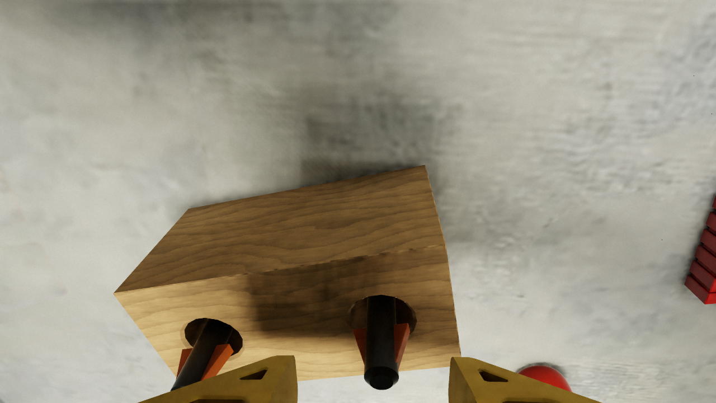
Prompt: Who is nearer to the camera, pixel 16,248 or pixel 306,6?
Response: Pixel 306,6.

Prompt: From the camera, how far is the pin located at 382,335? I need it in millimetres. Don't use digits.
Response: Ninety-nine millimetres.

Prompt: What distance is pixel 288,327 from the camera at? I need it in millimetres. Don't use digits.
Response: One hundred thirteen millimetres.

